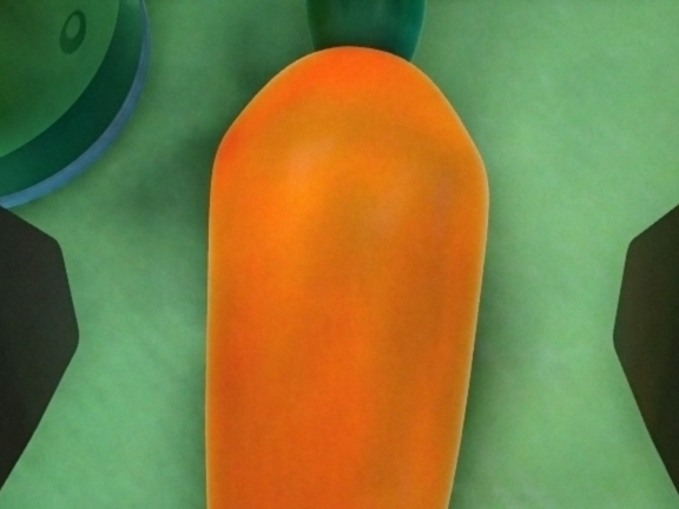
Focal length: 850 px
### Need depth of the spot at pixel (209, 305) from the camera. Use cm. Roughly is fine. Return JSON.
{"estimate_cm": 9}

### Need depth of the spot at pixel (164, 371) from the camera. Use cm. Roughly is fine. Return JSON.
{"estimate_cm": 10}

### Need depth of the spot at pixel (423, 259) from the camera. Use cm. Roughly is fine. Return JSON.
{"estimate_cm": 8}

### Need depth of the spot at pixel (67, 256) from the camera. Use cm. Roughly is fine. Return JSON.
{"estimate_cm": 11}

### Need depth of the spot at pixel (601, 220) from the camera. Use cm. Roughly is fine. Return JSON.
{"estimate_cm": 10}

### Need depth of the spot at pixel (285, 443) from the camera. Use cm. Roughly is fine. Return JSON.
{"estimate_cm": 8}

